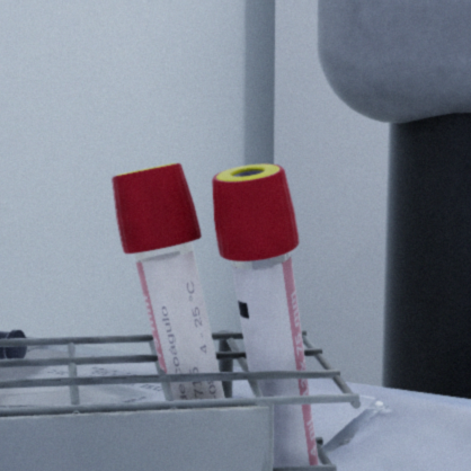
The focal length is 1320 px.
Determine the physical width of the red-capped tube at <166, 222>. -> 16 mm
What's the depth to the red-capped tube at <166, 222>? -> 268 mm
